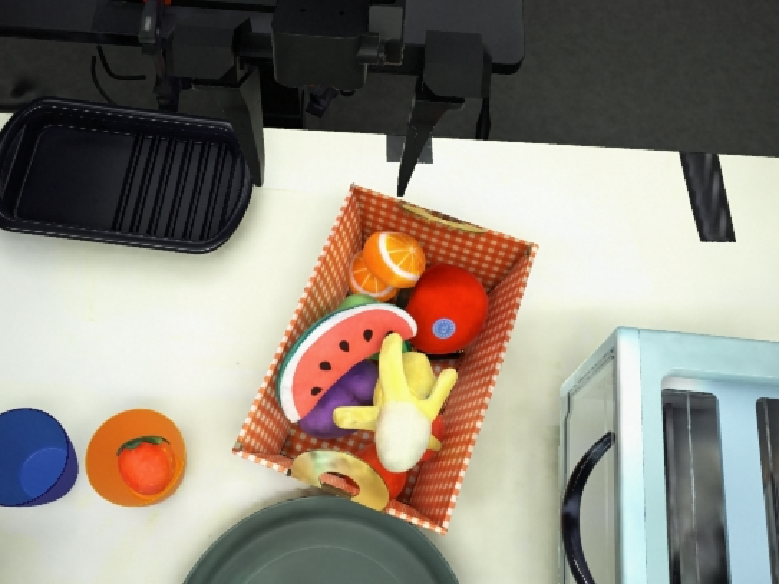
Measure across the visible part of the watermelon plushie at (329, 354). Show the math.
True span ≈ 12.4 cm
Edges: (277, 393), (397, 305)
Span in the image = √((397 - 277)² + (393 - 305)²) = 149 px
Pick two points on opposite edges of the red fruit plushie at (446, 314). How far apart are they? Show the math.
True span ≈ 7.5 cm
Edges: (419, 278), (468, 343)
Span in the image = √((468 - 419)² + (343 - 278)²) = 81 px
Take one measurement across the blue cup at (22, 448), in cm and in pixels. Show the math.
True span ≈ 8.6 cm
Edges: (22, 407), (22, 506)
Span in the image = 506 - 407 = 99 px
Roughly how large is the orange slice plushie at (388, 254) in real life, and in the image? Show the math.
True span ≈ 5.9 cm
Edges: (365, 243), (422, 272)
Span in the image = √((422 - 365)² + (272 - 243)²) = 64 px
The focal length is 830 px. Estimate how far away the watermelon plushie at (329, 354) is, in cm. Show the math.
Depth = focal length · true span / span in the image = 830 · 12.4 / 149 = 69.1 cm
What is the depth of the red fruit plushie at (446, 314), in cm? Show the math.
Depth = focal length · true span / span in the image = 830 · 7.5 / 81 = 76.9 cm
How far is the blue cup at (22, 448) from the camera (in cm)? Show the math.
Depth = focal length · true span / span in the image = 830 · 8.6 / 99 = 72.1 cm
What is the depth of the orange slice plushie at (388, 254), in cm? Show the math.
Depth = focal length · true span / span in the image = 830 · 5.9 / 64 = 76.5 cm
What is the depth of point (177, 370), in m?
0.773
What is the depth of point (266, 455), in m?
0.688
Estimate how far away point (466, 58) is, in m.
0.467
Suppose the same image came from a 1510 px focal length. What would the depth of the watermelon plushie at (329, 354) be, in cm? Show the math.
Depth = focal length · true span / span in the image = 1510 · 12.4 / 149 = 125.7 cm
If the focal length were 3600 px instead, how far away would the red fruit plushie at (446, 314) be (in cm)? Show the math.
Depth = focal length · true span / span in the image = 3600 · 7.5 / 81 = 333.3 cm
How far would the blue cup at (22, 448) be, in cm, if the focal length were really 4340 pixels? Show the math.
Depth = focal length · true span / span in the image = 4340 · 8.6 / 99 = 377.0 cm
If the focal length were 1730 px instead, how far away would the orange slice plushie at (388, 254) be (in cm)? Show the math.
Depth = focal length · true span / span in the image = 1730 · 5.9 / 64 = 159.5 cm
